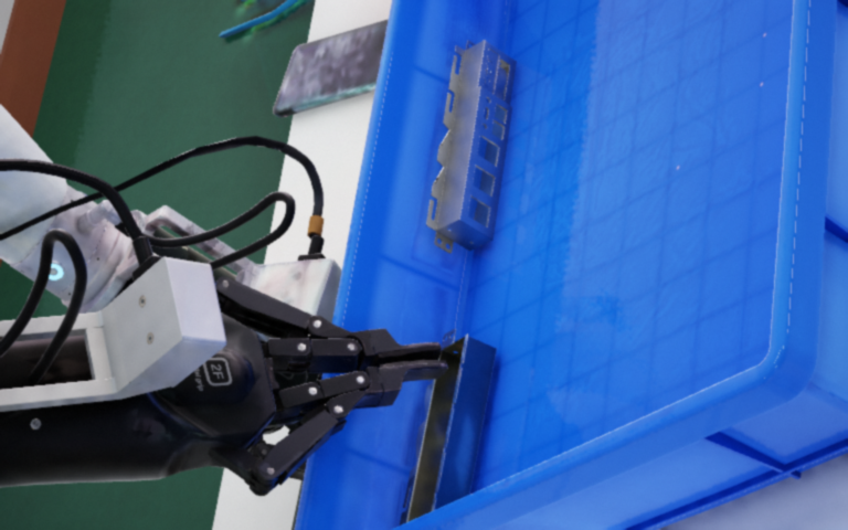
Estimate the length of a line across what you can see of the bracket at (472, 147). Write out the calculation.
Actual size ≈ 3.6 cm
Endpoints: (441, 142), (505, 153)
Apparent size = √((505 - 441)² + (153 - 142)²) = 65 px
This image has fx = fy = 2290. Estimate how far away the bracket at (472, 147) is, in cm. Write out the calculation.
Distance = focal length · actual size / apparent size = 2290 · 3.6 / 65 = 126.8 cm
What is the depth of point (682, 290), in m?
1.097
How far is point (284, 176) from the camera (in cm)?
207.4
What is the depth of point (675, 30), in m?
1.203
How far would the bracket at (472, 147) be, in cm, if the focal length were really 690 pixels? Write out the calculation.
Distance = focal length · actual size / apparent size = 690 · 3.6 / 65 = 38.2 cm
